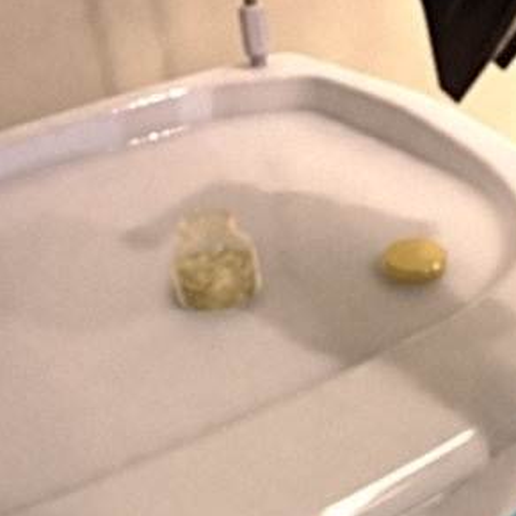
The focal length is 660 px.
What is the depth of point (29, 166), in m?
0.571
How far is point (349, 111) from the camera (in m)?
0.572
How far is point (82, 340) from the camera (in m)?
0.346
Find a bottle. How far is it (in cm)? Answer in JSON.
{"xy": [212, 266], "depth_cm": 34.2}
